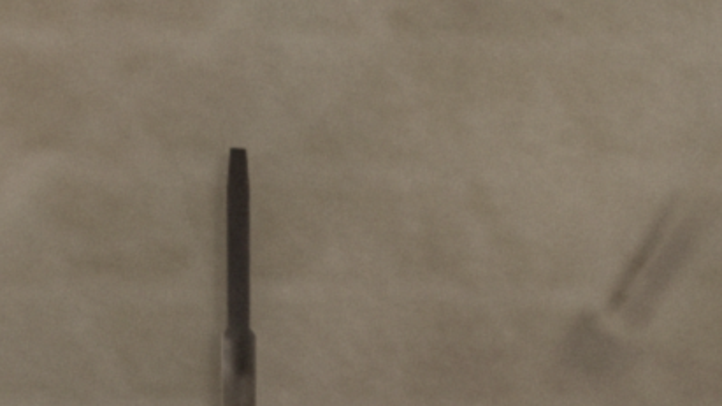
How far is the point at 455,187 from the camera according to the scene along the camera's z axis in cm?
16.8

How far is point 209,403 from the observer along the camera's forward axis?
167 millimetres

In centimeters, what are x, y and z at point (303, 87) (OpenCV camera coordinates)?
(-0.7, -1.4, 16.2)

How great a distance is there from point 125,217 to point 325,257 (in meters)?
0.03

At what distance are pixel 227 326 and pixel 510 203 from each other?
40 millimetres

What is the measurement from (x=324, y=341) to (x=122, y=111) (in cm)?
3.9

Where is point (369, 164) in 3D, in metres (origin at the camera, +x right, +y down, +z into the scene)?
(0.001, -0.005, 0.165)

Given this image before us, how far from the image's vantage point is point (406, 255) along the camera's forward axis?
168 mm

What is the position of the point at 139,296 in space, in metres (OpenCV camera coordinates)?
(-0.028, 0.012, 0.163)

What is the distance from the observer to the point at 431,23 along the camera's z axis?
16.4 cm

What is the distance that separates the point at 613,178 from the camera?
0.17 m

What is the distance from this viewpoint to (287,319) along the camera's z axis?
0.17 m

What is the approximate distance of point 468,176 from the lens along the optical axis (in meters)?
0.17

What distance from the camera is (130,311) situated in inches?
6.41

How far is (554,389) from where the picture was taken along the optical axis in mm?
175

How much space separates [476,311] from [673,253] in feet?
0.09
